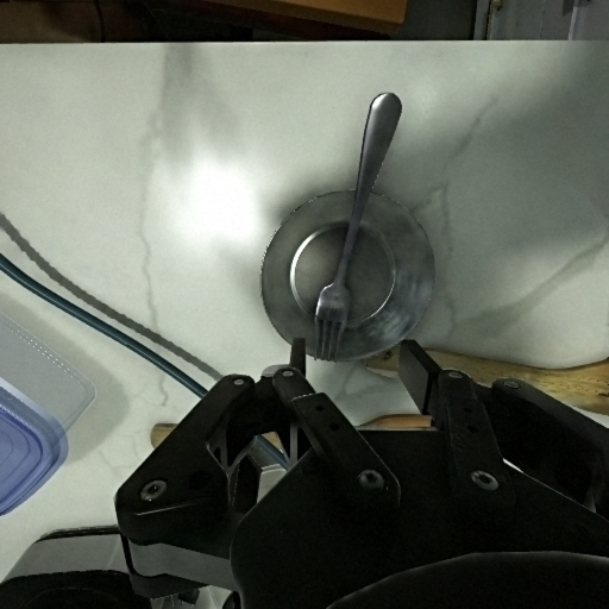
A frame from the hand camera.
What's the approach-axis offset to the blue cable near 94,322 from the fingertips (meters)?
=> 0.062 meters
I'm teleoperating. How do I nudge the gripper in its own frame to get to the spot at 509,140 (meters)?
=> 0.133 meters to the right, 0.128 meters up, 0.105 meters forward
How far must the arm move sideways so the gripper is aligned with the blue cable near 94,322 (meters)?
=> 0.184 meters to the left
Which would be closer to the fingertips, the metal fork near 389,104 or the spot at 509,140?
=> the metal fork
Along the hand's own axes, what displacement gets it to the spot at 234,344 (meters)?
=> 0.087 meters to the left, 0.037 meters down, 0.095 meters forward
